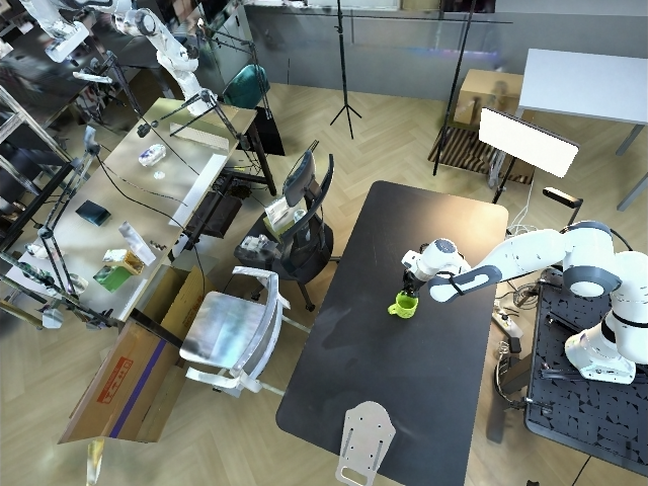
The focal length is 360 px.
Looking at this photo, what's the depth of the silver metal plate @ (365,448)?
1.28 meters.
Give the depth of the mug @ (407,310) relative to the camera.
1.45 meters.
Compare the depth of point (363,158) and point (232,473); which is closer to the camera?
Point (232,473).
